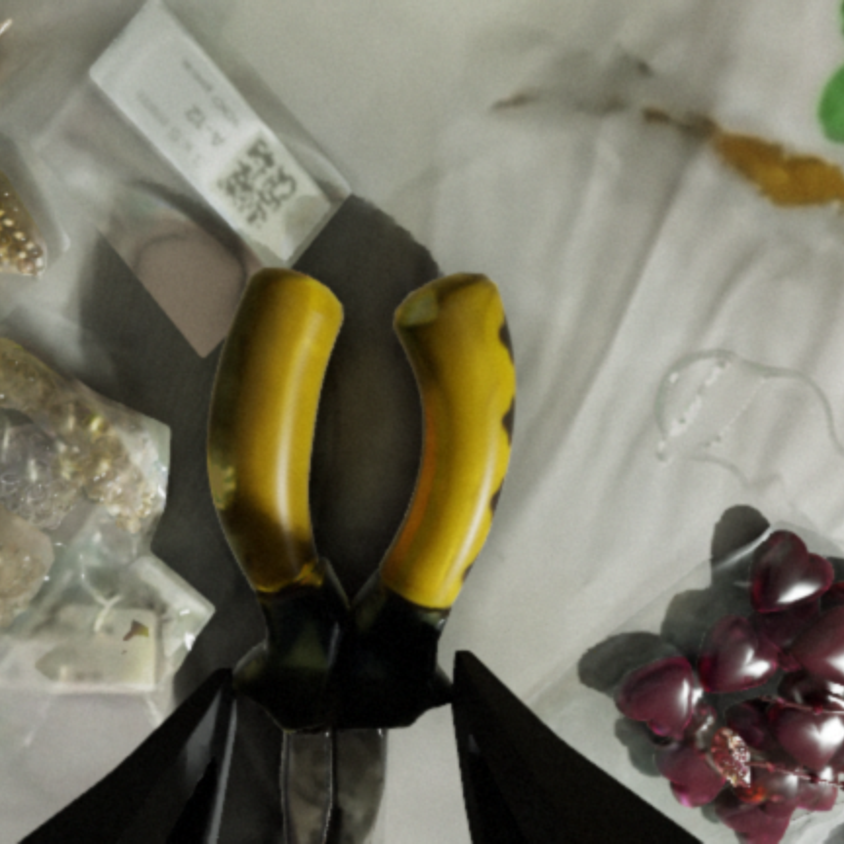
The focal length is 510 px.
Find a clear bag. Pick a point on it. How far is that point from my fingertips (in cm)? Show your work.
Where the fingertips would meet: at (345, 683), depth: about 10.4 cm
Clear bag: at (206, 141), depth: about 9.6 cm
Ahead = object depth - fingertip depth = 9.6 - 10.4 = -0.8 cm
Right of the fingertips: about -2.6 cm
Down from the fingertips: about -10.6 cm
Total distance = sqrt(ahead^2 + right^2 + down^2) = sqrt((-0.8)^2 + (-2.6)^2 + (-10.6)^2) = 10.9 cm
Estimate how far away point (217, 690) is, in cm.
9.0
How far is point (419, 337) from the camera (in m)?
0.09
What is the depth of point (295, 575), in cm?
9.7
